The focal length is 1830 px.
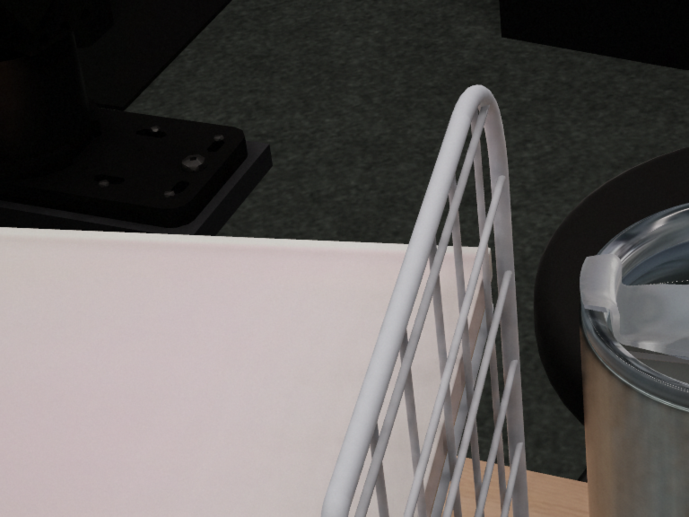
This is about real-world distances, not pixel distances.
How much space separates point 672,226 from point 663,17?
1.718 metres

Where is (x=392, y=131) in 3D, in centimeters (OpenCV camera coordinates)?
(5.6, -14.8, 213.5)

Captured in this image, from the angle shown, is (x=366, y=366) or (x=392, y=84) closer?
(x=366, y=366)

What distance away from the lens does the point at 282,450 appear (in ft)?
1.190

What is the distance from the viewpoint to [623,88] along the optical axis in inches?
85.03

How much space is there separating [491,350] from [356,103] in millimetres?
1813

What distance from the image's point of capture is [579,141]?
2.074 m

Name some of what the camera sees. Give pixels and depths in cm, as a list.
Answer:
- wire rack [383,360]: 29.4 cm

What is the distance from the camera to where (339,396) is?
375 millimetres

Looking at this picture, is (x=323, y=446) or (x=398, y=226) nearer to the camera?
(x=323, y=446)

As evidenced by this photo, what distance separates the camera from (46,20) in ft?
2.563

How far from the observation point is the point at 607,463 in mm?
462

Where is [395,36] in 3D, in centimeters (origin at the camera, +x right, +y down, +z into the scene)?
(6.4, -28.1, 232.5)

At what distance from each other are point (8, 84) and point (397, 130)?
135.3cm

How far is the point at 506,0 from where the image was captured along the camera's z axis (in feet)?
7.410

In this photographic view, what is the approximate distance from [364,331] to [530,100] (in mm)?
1793

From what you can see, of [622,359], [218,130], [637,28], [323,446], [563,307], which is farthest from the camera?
[637,28]

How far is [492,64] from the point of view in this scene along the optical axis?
2240 millimetres
